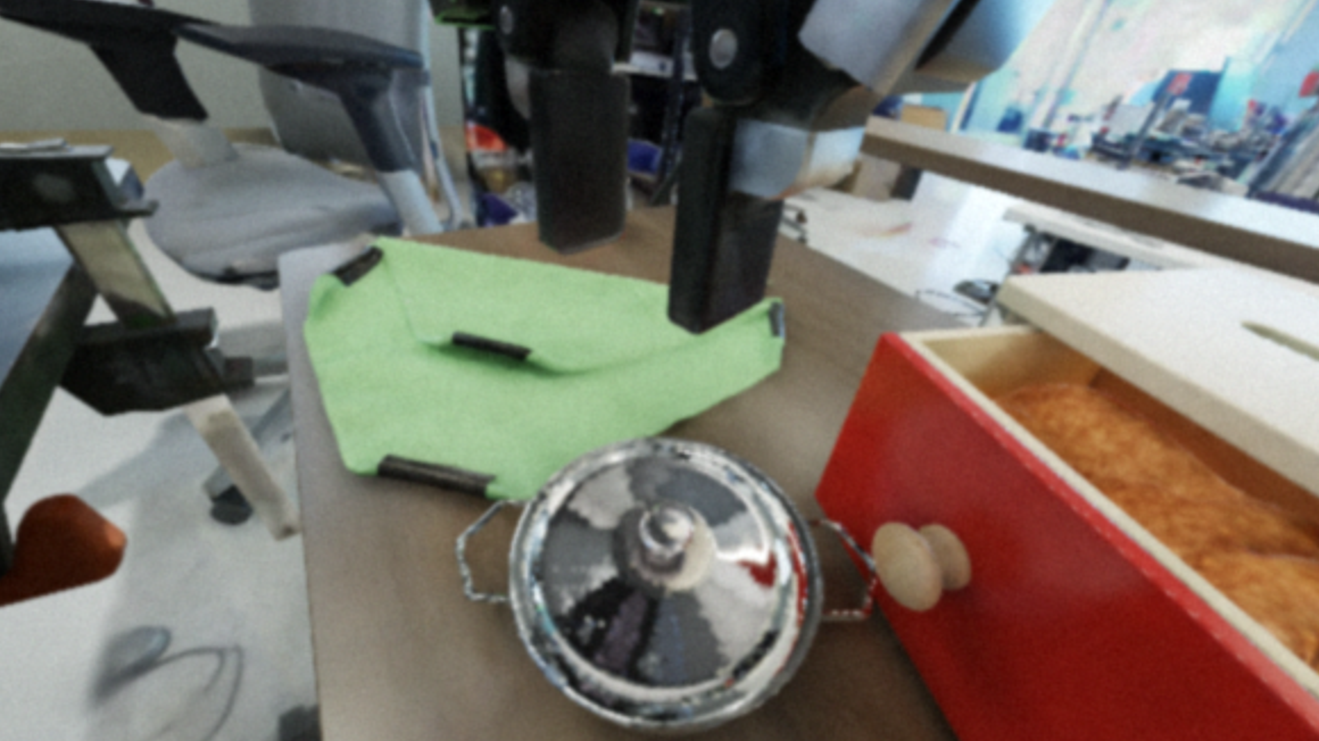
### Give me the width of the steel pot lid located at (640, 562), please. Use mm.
94

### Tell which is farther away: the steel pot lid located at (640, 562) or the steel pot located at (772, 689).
steel pot lid

